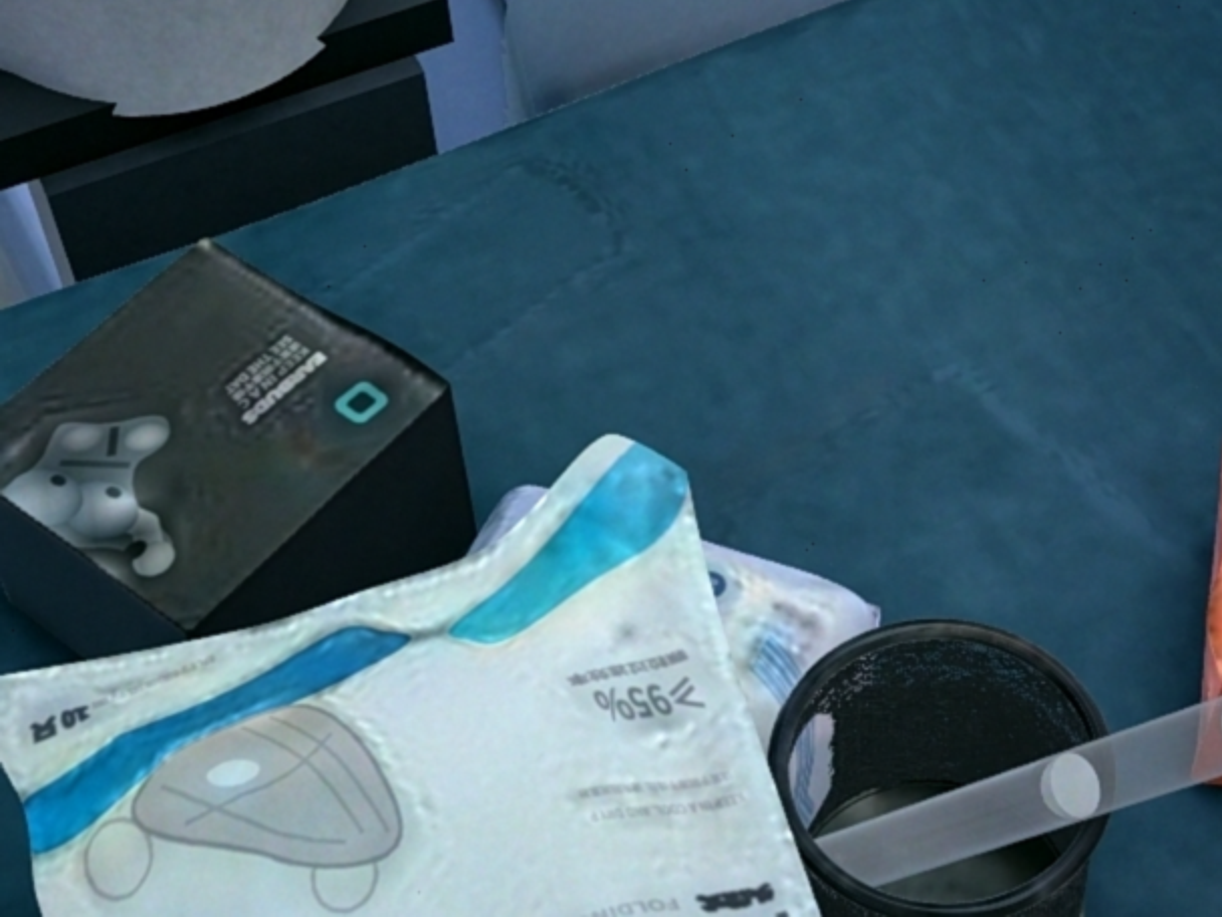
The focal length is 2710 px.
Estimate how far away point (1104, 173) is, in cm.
93.9
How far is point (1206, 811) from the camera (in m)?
0.789
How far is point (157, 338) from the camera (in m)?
0.799
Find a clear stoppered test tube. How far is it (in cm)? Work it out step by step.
Pixel: (1166, 751)
Edges: (1050, 756), (1074, 822)
Span in the image = sqrt((1074 - 1050)^2 + (822 - 756)^2) = 70 px
True span: about 1.7 cm
Distance from the camera = focal length * true span / span in the image = 2710 * 1.7 / 70 = 65.8 cm
